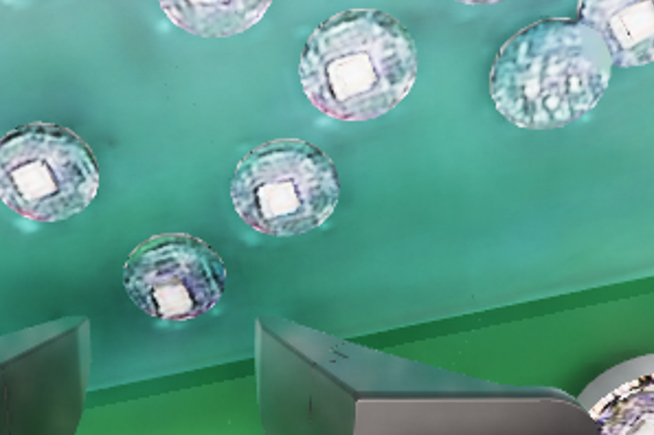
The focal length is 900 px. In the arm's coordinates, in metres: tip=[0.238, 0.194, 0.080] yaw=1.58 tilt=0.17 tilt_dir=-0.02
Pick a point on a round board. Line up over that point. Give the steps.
Round board: pixel (172, 266)
Going straight down, the gripper lands at: (174, 299)
Offset right in the image ≈ -0.001 m
Offset up in the image ≈ 0.007 m
Image right, in the arm's axes = (cos(yaw), sin(yaw)) = (cos(1.58), sin(1.58)) = (-0.009, 1.000)
Image up, in the arm's axes = (-sin(yaw), cos(yaw)) = (-1.000, -0.009)
Move = offset right × image right + offset up × image up = -0.001 × (-0.009, 1.000) + 0.007 × (-1.000, -0.009) = (-0.007, -0.001) m
New position = tip + move = (0.238, 0.194) + (-0.007, -0.001) = (0.231, 0.193) m
Distance to move = √((-0.007)² + (-0.001)²) = 0.007 m
Lined up to begin with (within 0.02 m)? 0.007 < 0.02, so yes
